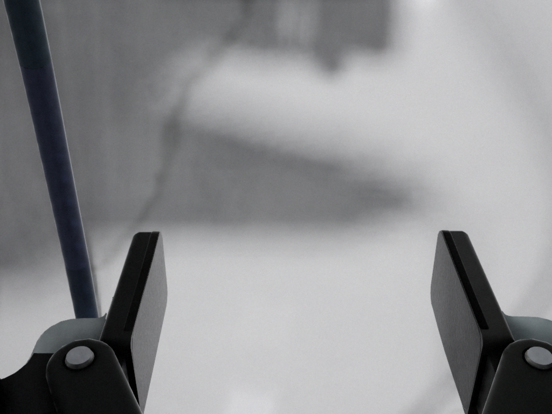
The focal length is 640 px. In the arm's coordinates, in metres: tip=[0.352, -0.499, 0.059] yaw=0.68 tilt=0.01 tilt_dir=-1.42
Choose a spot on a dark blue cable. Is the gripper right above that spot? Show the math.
Dark blue cable: at (40, 62)
Spot straight below the gripper: (292, 99)
Gap right in the picture: about -0.068 m
Gap up in the picture: about 0.035 m
Picture right, in the arm's axes = (cos(yaw), sin(yaw)) = (cos(0.68), sin(0.68)) = (0.778, 0.629)
Picture up, in the arm's axes = (-sin(yaw), cos(yaw)) = (-0.629, 0.778)
Move = gap right * picture right + gap up * picture up = -0.068 * (0.778, 0.629) + 0.035 * (-0.629, 0.778) = (-0.075, -0.016) m
Target = tip + move = (0.352, -0.499) + (-0.075, -0.016) = (0.277, -0.515) m
Length of the move = sqrt((-0.075)^2 + (-0.016)^2) = 0.077 m
Lined up (within 0.02 m)? 0.077 >= 0.02, so no
